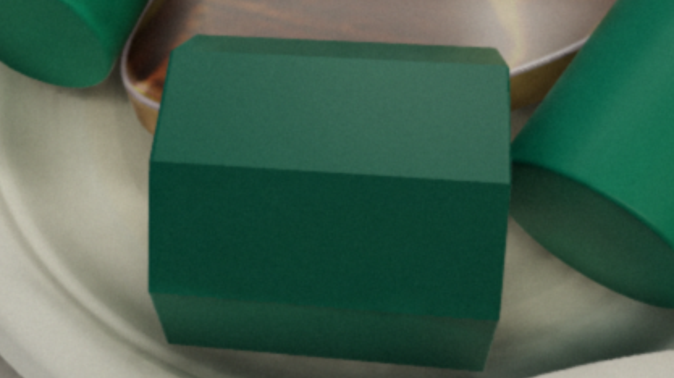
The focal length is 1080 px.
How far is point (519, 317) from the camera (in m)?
0.15
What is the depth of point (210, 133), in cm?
12.2
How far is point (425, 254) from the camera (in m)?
0.12
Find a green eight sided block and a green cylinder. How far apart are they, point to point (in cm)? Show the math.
Green eight sided block: pixel (303, 201), depth ≈ 11.9 cm
Green cylinder: pixel (661, 146), depth ≈ 12.3 cm
Difference in the image plane ≈ 4.2 cm
Depth difference = 12.3 − 11.9 = 0.4 cm
Straight-line distance = √(difference in the image plane² + depth difference²) = √(4.2² + 0.4²) = 4.2 cm
